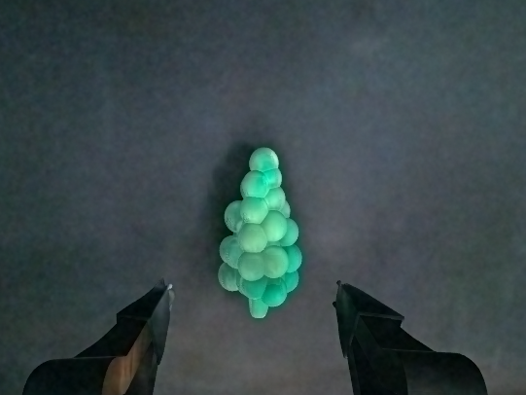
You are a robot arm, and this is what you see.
How far left/right must the TCP travel to sit in line with the spot at pixel (155,53)? Report lengths in inches. Reply in plain English.
Maybe 1.8 in left.

In this wrist-cam shot, is the spot at pixel (182,266) on the left or the right side of the fingers? Reply in plain English.
That's left.

Break down the path from the hand to the green grapes seen at (249,266) into its three gripper-frame parts. Report lengths in inches. Reply in plain English.
0.1 in left, 0.0 in up and 1.0 in forward, gripper frame.

Gripper pointing at the spot at pixel (229,341) with under 1 in of offset from its axis? Yes or no?
no

